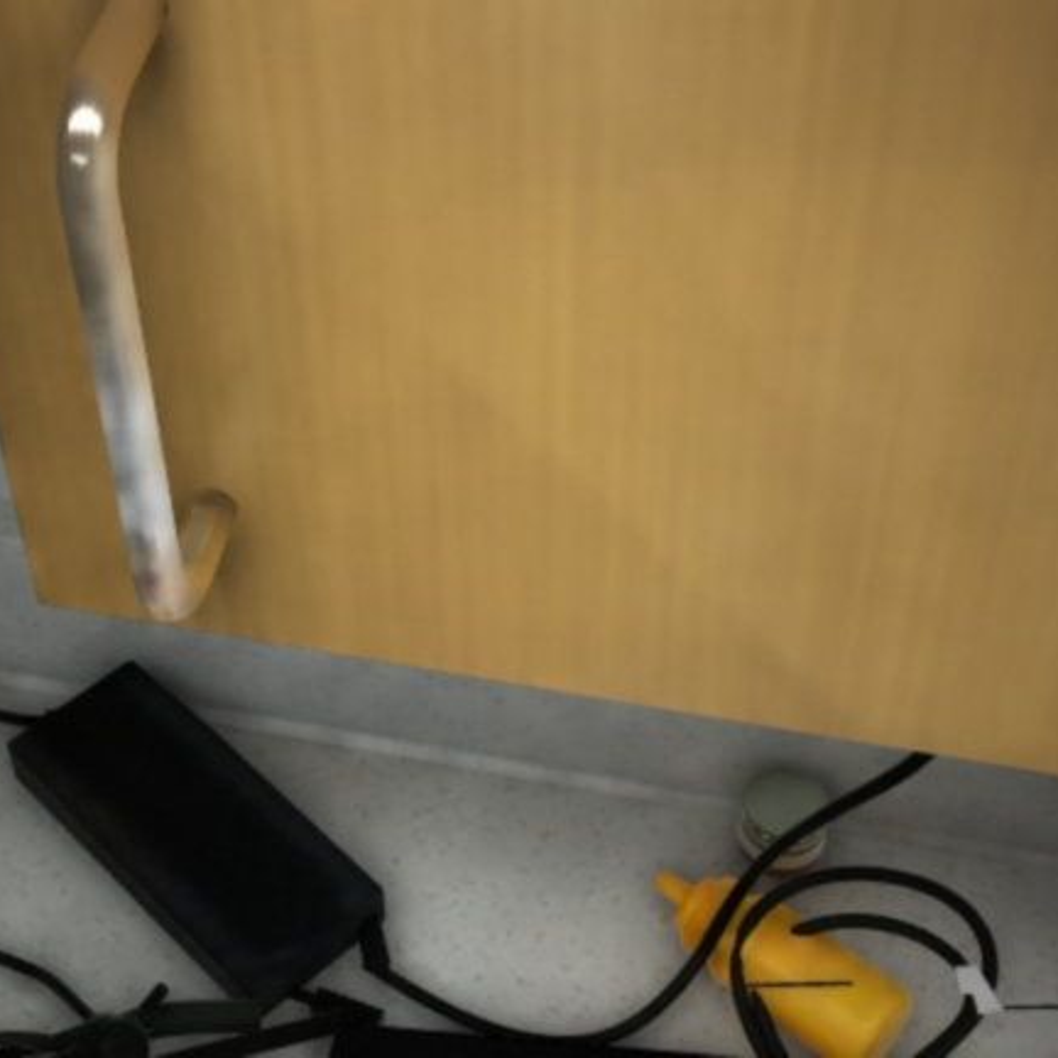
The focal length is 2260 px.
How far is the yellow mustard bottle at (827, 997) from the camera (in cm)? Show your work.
True size ≈ 6.8 cm
Edge pixels: (744, 941), (893, 1042)
Size in pixels = √((893 - 744)² + (1042 - 941)²) = 180 px
Distance from the camera = focal length × true size / size in pixels = 2260 × 6.8 / 180 = 85.4 cm
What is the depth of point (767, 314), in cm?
31.9
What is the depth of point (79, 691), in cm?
103.7
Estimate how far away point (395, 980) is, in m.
0.916
